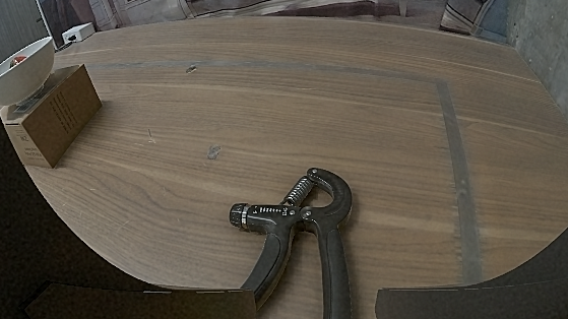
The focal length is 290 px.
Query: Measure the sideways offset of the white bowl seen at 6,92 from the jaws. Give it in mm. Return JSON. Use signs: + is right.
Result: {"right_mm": -406}
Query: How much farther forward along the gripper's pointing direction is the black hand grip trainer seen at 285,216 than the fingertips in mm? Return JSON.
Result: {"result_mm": 124}
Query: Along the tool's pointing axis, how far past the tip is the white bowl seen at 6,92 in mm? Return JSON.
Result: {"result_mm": 160}
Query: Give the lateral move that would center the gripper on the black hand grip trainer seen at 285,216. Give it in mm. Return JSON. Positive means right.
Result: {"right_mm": -22}
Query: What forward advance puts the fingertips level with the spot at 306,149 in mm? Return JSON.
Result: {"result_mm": 221}
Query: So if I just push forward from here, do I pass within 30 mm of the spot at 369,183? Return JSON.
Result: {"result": false}
